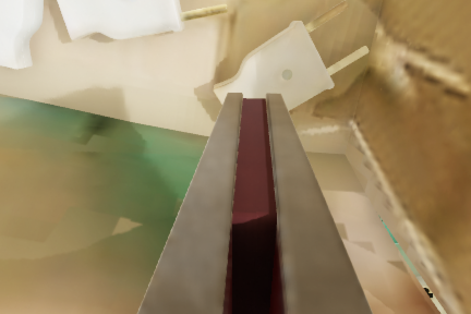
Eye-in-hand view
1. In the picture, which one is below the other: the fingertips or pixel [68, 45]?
The fingertips appear below pixel [68, 45] in the picture.
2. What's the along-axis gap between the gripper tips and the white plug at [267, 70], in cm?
Around 5.9 cm to go.
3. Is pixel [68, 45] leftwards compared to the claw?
yes
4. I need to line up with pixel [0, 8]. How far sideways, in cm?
It's 9.2 cm to the left.
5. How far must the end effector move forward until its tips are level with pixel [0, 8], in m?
About 0.056 m.
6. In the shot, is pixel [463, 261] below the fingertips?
Yes.
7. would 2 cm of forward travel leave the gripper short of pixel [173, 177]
yes
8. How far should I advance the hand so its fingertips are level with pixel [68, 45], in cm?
7.0 cm in the pointing direction.
